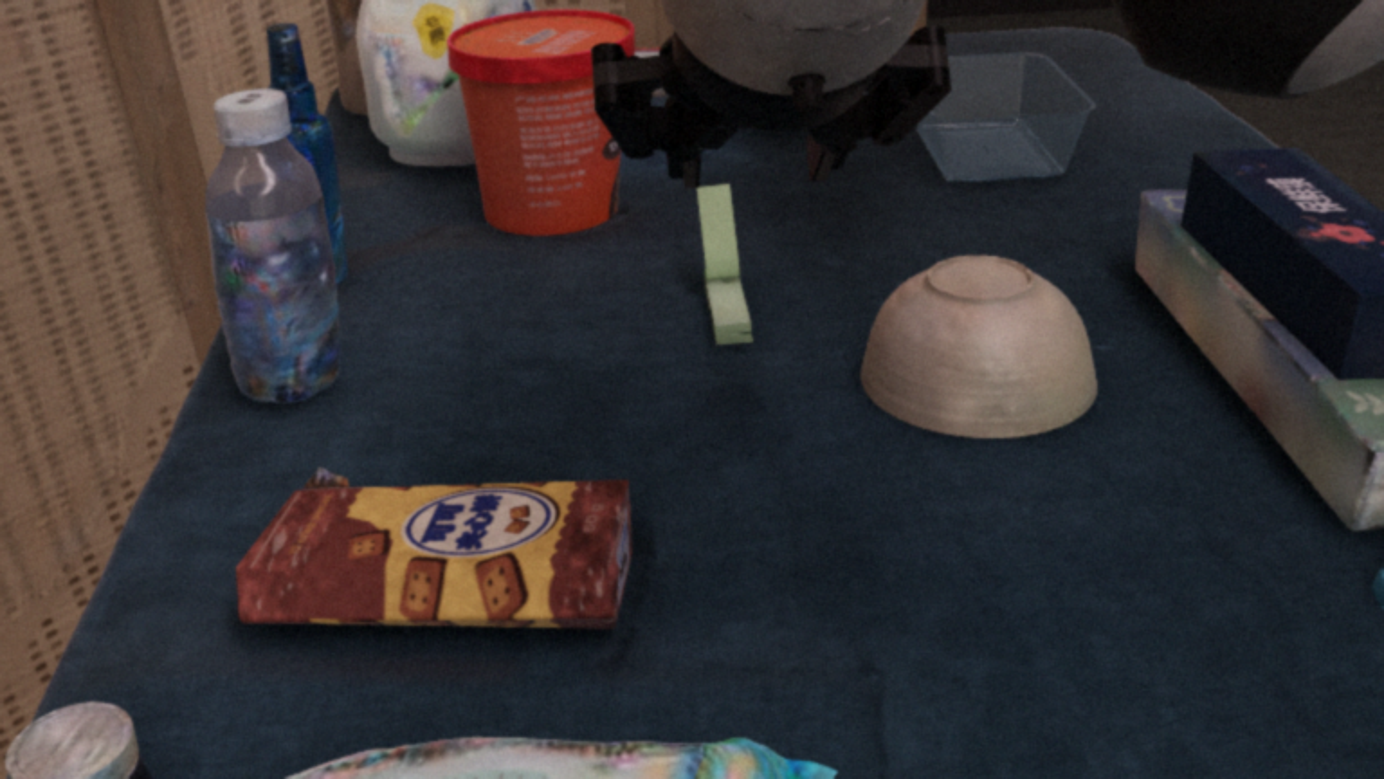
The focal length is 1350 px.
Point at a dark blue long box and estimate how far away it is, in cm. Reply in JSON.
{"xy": [1294, 208], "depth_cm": 62.7}
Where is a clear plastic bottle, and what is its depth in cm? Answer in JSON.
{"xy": [258, 271], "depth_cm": 64.0}
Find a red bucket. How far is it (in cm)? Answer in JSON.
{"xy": [539, 125], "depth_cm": 81.6}
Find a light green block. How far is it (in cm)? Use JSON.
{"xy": [719, 294], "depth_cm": 75.2}
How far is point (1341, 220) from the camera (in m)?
0.614
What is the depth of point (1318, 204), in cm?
63.0
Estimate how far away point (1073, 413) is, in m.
0.637
